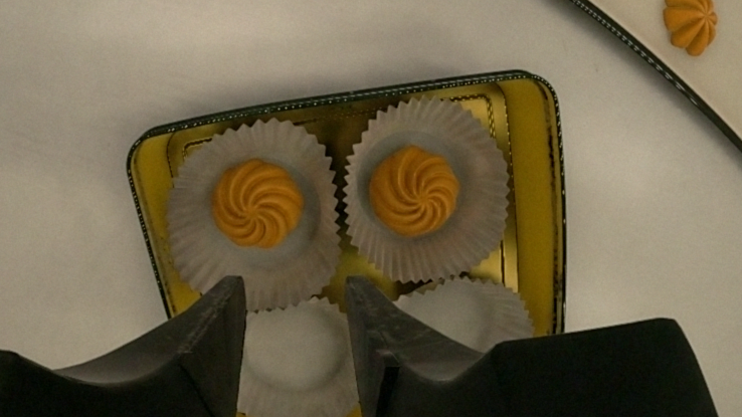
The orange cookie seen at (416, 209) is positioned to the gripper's right.
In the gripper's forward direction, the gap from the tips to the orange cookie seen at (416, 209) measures 57 millimetres.
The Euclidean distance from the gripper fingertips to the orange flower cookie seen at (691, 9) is 256 millimetres.
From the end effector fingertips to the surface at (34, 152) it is 171 millimetres.
